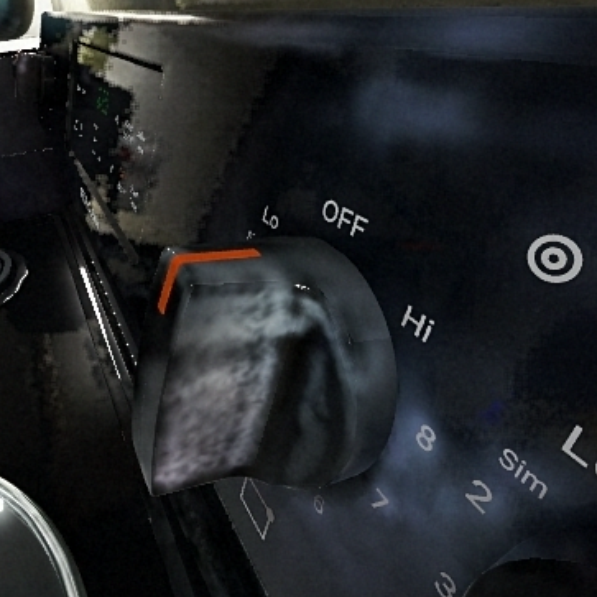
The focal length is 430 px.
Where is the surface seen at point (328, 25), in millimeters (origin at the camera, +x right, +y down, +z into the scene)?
(6, -59, 84)

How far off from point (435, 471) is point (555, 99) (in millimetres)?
59

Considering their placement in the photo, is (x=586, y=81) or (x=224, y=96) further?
(x=224, y=96)

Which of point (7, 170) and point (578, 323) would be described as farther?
point (7, 170)

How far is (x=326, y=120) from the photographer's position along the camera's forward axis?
3.44 inches

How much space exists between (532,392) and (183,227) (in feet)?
0.385

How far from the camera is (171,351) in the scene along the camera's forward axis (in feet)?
0.228

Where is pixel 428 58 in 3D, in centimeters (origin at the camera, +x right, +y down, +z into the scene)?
(2.1, -4.0, 6.8)

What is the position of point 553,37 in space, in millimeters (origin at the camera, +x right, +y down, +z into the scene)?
(32, -34, 56)

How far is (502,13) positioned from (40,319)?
0.476 meters

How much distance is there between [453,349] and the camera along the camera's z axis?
7.4 cm

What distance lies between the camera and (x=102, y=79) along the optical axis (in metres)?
0.239

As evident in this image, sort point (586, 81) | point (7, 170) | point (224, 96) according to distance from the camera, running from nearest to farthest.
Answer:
point (586, 81), point (224, 96), point (7, 170)

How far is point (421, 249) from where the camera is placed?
7.5 centimetres

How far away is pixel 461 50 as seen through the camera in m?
0.064

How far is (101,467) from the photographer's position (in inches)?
12.24

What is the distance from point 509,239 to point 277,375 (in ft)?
0.148

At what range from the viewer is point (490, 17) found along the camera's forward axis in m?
0.062

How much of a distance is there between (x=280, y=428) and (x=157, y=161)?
0.411 ft

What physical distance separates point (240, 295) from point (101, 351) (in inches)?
14.27

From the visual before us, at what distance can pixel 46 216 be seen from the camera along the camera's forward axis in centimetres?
58.7

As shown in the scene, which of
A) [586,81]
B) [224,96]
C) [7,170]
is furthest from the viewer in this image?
[7,170]

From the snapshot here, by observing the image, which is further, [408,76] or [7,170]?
[7,170]
